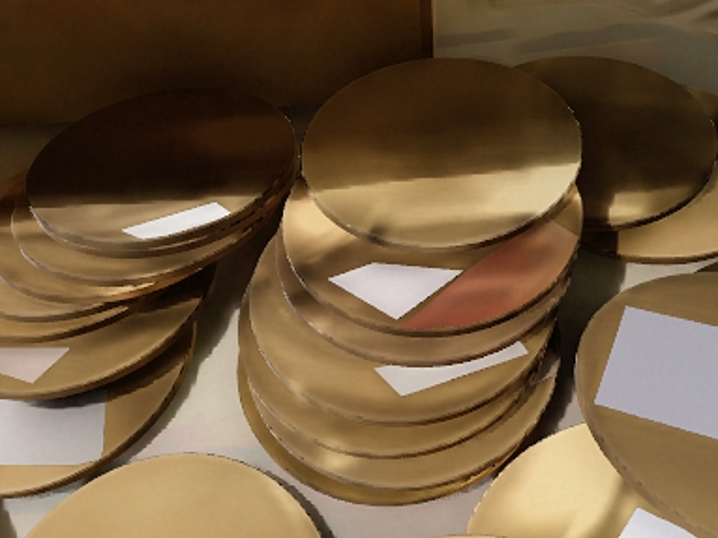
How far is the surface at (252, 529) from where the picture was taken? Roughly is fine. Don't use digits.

Ten centimetres.

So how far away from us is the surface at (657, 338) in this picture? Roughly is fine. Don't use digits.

Eleven centimetres.

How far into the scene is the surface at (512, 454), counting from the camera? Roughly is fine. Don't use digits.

Eleven centimetres.

